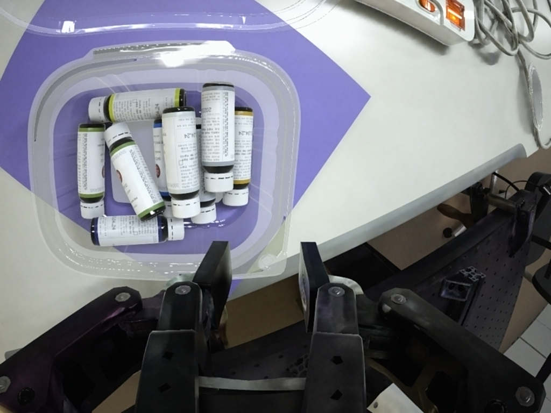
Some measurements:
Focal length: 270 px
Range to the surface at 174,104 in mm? Along the camera's viewing axis, the surface at 174,104 is 179 mm out.
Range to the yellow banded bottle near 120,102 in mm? Along the camera's viewing axis, the yellow banded bottle near 120,102 is 169 mm out.
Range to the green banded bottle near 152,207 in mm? Along the camera's viewing axis, the green banded bottle near 152,207 is 184 mm out.
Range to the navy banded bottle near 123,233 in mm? Along the camera's viewing axis, the navy banded bottle near 123,233 is 187 mm out.
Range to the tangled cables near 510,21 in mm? Along the camera's viewing axis, the tangled cables near 510,21 is 222 mm out.
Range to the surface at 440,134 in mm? Along the camera's viewing axis, the surface at 440,134 is 272 mm out.
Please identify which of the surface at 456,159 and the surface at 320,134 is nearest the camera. Of the surface at 320,134 and the surface at 456,159, the one nearer the lens is the surface at 320,134.
